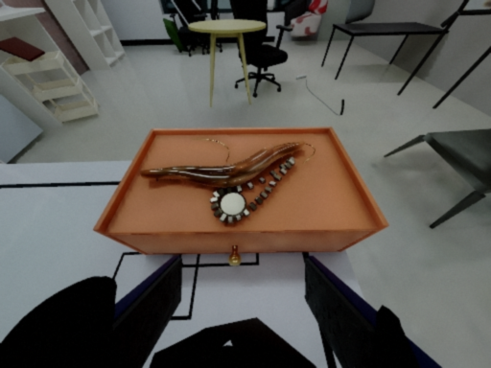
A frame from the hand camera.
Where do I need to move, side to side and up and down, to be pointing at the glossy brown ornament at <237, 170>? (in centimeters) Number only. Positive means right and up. -0.7, 7.3
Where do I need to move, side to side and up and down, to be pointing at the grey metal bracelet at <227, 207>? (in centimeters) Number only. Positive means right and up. -1.5, 3.8
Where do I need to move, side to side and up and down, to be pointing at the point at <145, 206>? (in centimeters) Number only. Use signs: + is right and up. -9.5, 3.8
